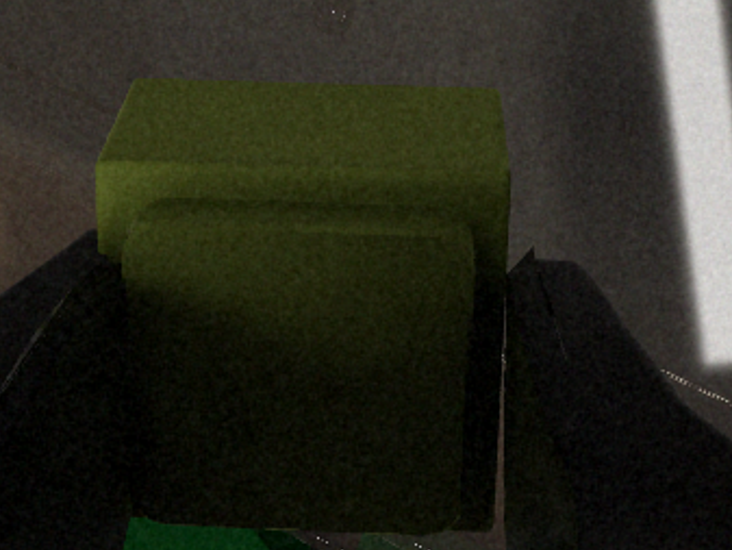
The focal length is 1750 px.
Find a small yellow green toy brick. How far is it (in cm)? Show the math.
Pixel: (333, 320)
Endpoints: (293, 530), (306, 83)
Apparent size = sqrt((306 - 293)**2 + (530 - 83)**2) = 447 px
Physical size ~ 3.6 cm
Distance = focal length * physical size / apparent size = 1750 * 3.6 / 447 = 14.1 cm
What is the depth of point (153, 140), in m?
0.138
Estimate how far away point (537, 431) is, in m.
0.110
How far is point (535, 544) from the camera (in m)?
0.107
